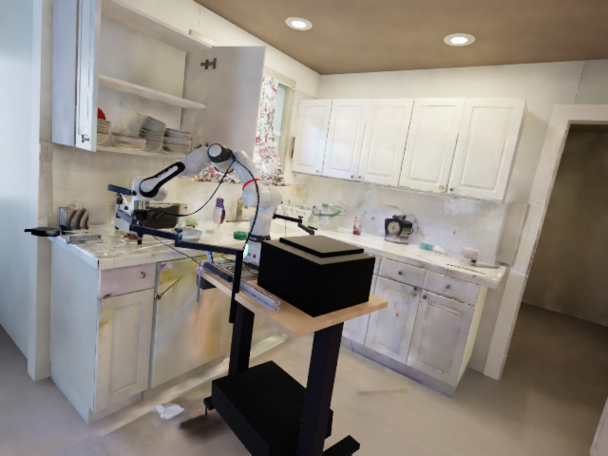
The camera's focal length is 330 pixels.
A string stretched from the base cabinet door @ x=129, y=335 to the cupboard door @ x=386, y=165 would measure 2.23m.
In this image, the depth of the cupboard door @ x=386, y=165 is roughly 2.83m.
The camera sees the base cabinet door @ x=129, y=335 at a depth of 1.70m.
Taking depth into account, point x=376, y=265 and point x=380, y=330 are 0.51m apart.
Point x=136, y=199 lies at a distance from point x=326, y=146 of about 1.88m.
